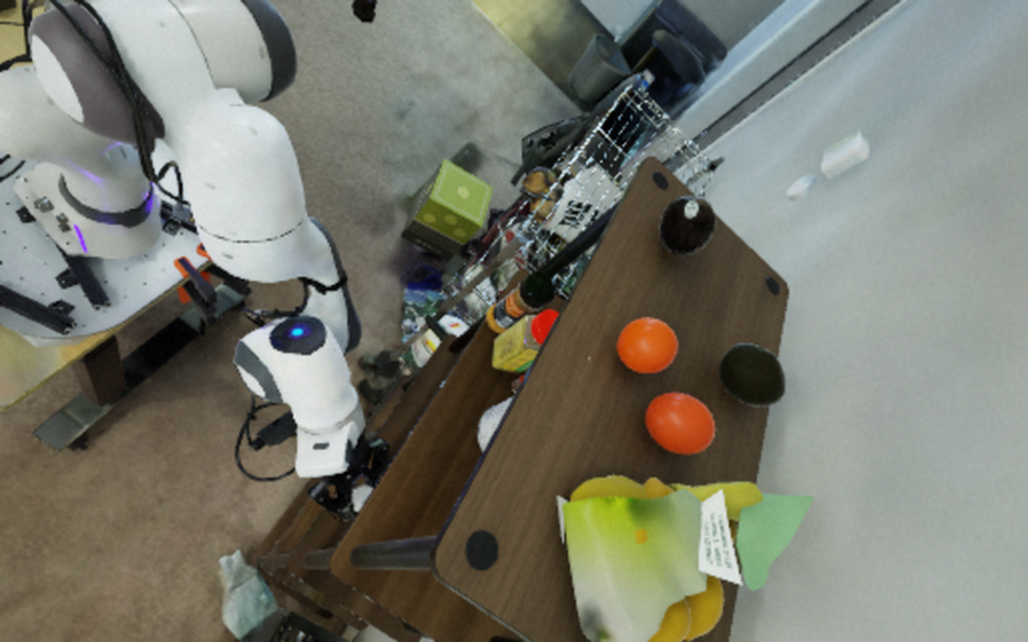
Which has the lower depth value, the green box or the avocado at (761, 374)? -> Pretty sure it's the avocado.
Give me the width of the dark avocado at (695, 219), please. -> Around 66 millimeters across.
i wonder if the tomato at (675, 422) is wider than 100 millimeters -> no
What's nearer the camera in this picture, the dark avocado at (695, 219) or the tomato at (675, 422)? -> I'd say the tomato.
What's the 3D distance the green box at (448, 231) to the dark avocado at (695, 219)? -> 1538 millimeters
